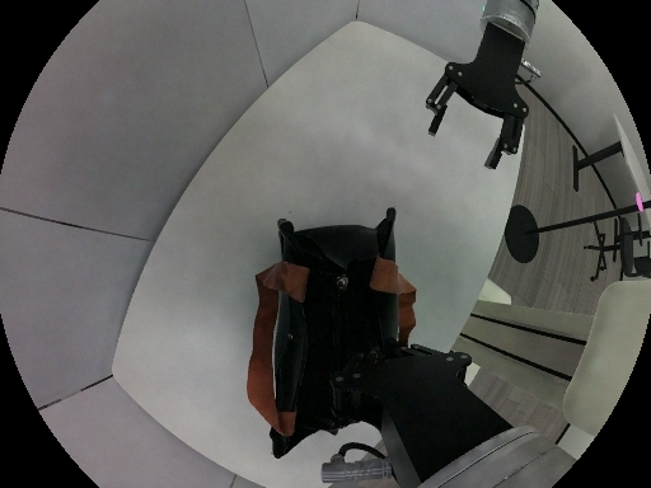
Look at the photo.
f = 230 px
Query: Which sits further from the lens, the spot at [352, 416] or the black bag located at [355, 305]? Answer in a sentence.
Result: That would be the black bag located at [355, 305].
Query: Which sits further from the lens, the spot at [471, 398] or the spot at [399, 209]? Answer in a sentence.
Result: That would be the spot at [399, 209].
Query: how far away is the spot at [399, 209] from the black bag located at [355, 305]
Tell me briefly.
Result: Around 252 mm.
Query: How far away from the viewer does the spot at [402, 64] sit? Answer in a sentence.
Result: It's about 422 mm away.
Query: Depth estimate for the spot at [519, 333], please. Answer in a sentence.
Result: It's about 408 mm away.
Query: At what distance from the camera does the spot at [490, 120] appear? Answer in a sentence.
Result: Its depth is about 413 mm.
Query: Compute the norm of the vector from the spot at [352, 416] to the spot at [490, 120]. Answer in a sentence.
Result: The distance is about 651 mm.
